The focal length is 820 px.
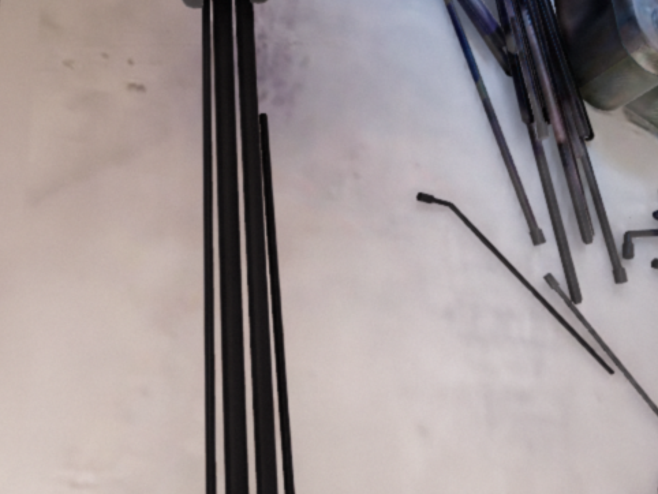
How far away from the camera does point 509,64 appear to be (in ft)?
0.990

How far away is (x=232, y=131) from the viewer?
0.146 metres

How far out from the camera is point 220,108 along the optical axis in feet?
0.481

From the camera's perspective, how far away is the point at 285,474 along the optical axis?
130 mm

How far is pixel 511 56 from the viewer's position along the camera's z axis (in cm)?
30.1

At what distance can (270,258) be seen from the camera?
0.141m

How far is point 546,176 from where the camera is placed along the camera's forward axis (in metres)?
0.294

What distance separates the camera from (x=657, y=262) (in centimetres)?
30.4

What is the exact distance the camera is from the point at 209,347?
0.132 metres
